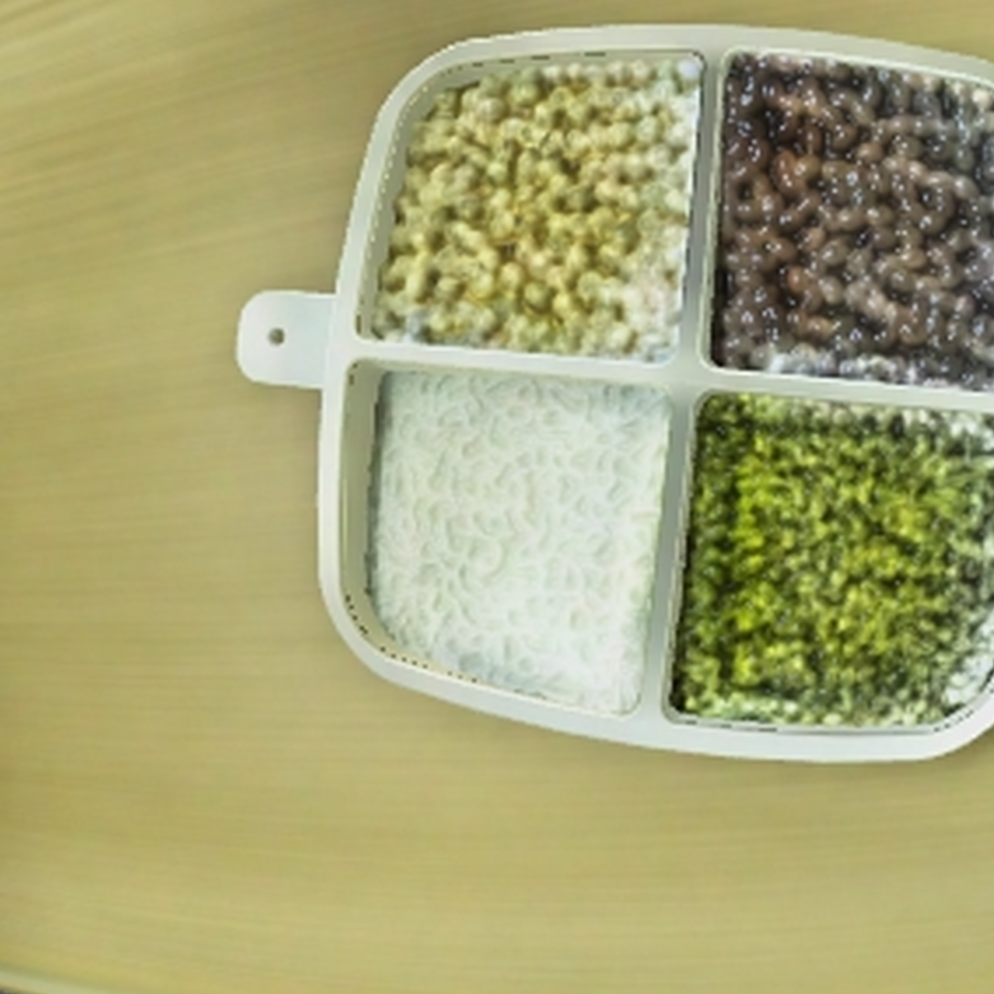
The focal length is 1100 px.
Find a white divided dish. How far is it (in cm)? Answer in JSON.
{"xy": [309, 348], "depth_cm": 26.2}
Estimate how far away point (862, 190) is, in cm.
23.7
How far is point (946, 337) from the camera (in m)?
0.234
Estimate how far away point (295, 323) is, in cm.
26.3
